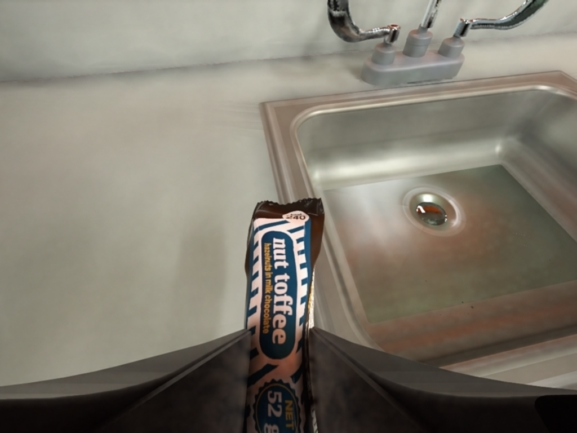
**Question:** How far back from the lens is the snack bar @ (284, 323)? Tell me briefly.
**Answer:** That's 7.7 cm.

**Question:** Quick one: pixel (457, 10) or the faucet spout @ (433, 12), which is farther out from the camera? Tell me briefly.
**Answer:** My answer is pixel (457, 10).

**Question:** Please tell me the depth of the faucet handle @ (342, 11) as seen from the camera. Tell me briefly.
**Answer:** Roughly 27.8 cm.

